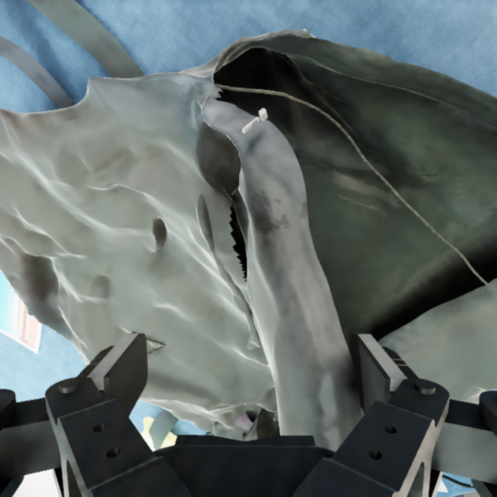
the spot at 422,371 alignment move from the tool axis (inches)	right 4.7, then down 2.3
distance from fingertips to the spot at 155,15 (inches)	8.4
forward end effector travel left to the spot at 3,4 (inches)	5.4
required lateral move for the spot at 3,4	left
